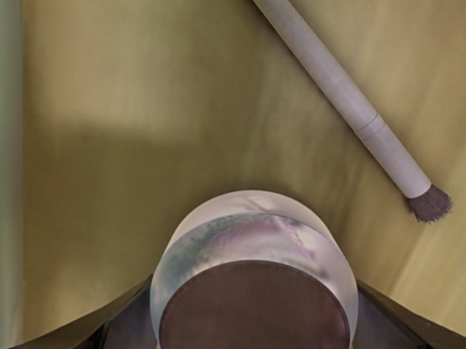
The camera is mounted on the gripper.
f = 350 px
Give the distance from the end effector fingertips to the makeup brush. Tell me briefly. Answer: From the end effector fingertips to the makeup brush it is 4.0 in.
